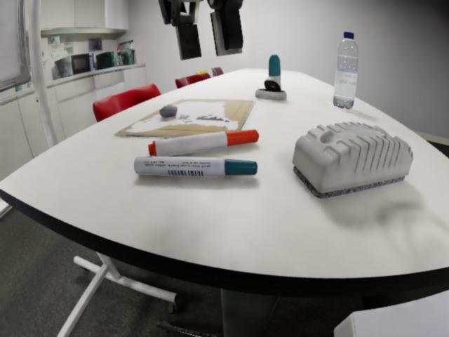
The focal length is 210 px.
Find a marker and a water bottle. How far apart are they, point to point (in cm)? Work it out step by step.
Marker: at (168, 165), depth ≈ 19.4 cm
Water bottle: at (342, 73), depth ≈ 45.2 cm
Difference in the image plane ≈ 43.8 cm
Depth difference = 45.2 − 19.4 = 25.8 cm
Total distance = √(difference in the image plane² + depth difference²) = √(43.8² + 25.8²) = 50.8 cm
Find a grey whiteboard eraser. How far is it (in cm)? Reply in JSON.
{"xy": [325, 153], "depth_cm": 16.0}
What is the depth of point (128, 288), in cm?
77.0
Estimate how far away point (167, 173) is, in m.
0.198
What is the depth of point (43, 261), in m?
0.800
